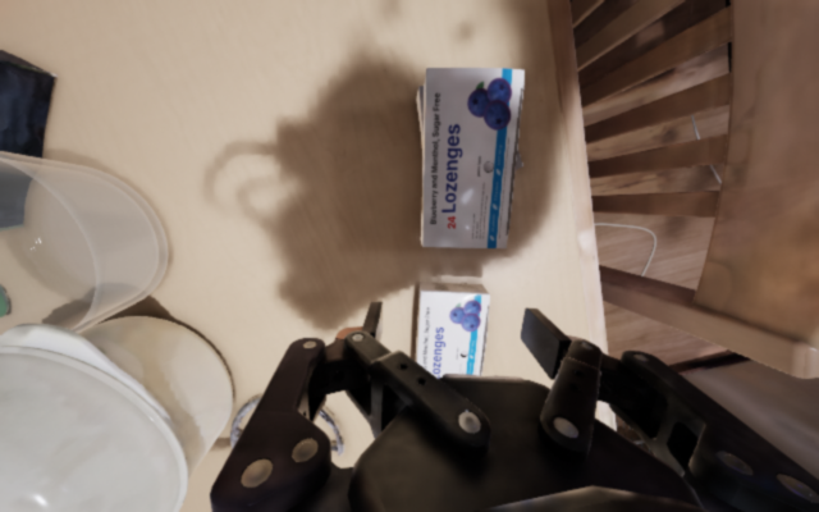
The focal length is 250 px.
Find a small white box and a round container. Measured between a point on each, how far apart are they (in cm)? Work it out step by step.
Small white box: at (470, 196), depth ≈ 18.3 cm
Round container: at (195, 405), depth ≈ 23.7 cm
Gap in the image plane ≈ 30.4 cm
Depth gap = 23.7 − 18.3 = 5.4 cm
Straight-line distance = √(gap in the image plane² + depth gap²) = √(30.4² + 5.4²) = 30.9 cm
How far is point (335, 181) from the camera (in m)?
0.241
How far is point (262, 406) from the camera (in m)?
0.073
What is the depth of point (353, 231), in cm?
25.2
